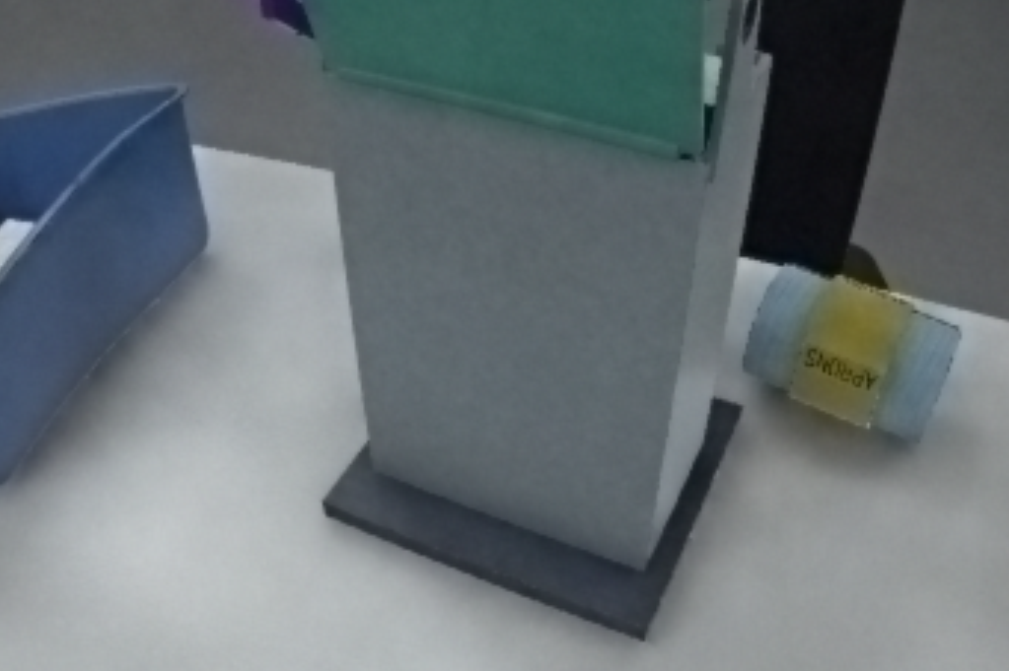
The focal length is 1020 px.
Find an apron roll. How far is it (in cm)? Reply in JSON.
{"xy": [912, 359], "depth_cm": 51.7}
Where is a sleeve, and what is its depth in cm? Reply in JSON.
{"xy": [856, 335], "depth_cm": 52.5}
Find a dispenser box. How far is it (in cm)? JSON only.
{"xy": [542, 441], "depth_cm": 44.8}
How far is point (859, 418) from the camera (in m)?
0.540
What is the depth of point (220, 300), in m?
0.642
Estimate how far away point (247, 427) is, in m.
0.561
